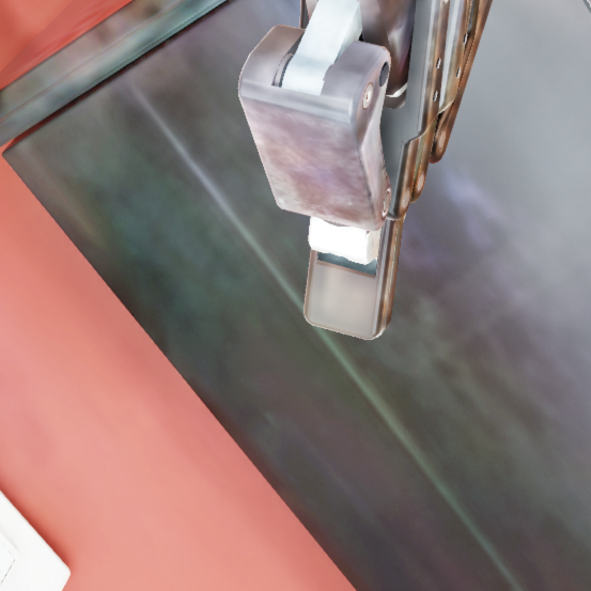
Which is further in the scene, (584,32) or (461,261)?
(461,261)

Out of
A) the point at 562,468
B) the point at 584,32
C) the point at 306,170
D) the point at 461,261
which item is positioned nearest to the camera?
the point at 306,170

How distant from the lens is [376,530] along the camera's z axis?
85.1 centimetres

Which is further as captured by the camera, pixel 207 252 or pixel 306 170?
pixel 207 252

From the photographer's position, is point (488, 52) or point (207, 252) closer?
point (488, 52)

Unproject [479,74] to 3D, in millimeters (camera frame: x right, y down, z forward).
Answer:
(82, -99, 701)

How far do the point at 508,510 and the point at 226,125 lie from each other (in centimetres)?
25.5

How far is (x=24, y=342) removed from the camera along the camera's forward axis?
79.3 centimetres

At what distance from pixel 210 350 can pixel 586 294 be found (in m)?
0.198

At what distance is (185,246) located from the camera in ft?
2.576

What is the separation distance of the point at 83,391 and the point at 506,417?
0.219m

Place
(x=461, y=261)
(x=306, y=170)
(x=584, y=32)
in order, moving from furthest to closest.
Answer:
(x=461, y=261) → (x=584, y=32) → (x=306, y=170)

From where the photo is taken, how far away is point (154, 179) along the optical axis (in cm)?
76.9

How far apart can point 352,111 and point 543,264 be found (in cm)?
42.3

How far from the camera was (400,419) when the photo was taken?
0.809 metres

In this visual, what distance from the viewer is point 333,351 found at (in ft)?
2.615

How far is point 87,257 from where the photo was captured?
31.60 inches

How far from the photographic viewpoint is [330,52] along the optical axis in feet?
1.118

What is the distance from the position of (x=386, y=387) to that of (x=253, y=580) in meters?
0.147

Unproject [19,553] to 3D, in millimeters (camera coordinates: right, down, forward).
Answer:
(-126, 118, 716)

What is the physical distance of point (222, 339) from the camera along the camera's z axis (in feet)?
2.656

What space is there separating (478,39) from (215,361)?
1.343 ft

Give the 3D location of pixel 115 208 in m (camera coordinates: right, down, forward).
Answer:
(-0.090, -0.043, 0.783)
